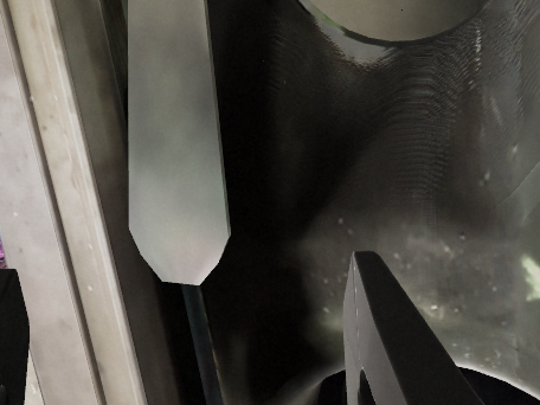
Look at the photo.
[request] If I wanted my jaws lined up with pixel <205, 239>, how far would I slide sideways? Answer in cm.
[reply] 0.3 centimetres to the right.
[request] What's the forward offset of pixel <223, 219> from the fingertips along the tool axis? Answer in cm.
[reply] 1.4 centimetres.
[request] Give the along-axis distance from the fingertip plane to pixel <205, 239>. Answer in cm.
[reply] 1.3 centimetres.
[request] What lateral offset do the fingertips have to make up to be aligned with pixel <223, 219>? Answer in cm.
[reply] 0.5 centimetres to the right.
